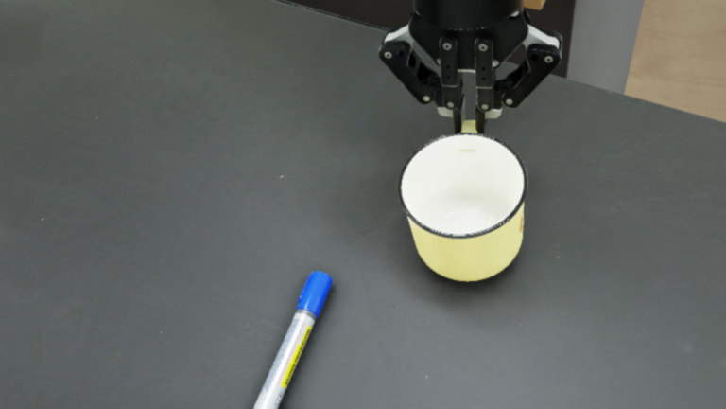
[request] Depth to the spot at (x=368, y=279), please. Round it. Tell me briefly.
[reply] In this image, the depth of the spot at (x=368, y=279) is roughly 23 in.
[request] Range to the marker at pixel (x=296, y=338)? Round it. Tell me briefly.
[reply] Relative to the camera, the marker at pixel (x=296, y=338) sits at a depth of 21 in.
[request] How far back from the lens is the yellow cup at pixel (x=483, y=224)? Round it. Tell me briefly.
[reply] The camera is separated from the yellow cup at pixel (x=483, y=224) by 23 in.
